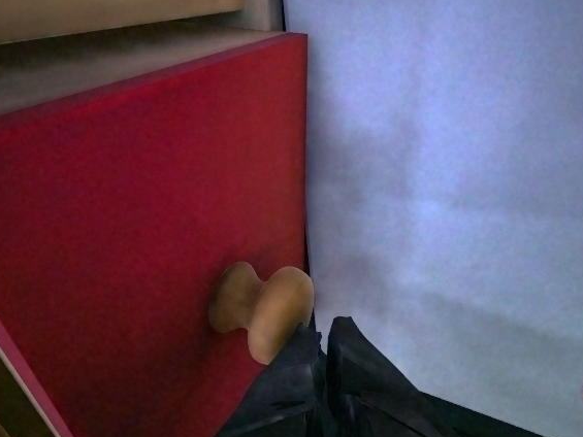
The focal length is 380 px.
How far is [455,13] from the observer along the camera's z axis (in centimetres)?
8.4

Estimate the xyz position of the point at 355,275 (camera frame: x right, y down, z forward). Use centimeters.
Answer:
(2.4, 2.1, 13.9)

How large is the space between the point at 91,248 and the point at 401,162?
0.273 feet

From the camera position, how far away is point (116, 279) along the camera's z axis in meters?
0.062

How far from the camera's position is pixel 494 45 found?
8.3 cm

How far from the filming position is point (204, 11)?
9.2cm

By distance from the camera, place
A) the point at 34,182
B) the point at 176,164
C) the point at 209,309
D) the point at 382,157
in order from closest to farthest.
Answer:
the point at 34,182, the point at 176,164, the point at 209,309, the point at 382,157

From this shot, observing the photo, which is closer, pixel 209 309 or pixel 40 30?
pixel 40 30

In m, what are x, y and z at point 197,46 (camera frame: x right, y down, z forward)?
(-0.021, -0.038, 0.083)

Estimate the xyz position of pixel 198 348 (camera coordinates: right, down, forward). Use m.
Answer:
(-0.022, 0.031, 0.091)

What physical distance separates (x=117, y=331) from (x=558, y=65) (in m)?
0.103

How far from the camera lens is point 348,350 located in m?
0.071

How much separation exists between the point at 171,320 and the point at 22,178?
43mm

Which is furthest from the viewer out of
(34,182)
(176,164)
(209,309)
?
(209,309)

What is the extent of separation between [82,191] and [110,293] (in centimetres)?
1.8

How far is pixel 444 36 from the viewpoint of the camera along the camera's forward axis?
8.7cm

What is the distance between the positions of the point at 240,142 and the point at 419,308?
88 millimetres

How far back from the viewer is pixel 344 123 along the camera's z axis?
11.1cm

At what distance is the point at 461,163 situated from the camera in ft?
0.328

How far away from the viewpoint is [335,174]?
121 mm

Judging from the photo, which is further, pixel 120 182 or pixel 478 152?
pixel 478 152

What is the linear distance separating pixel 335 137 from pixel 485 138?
0.136 feet

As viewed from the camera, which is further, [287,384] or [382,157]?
[382,157]
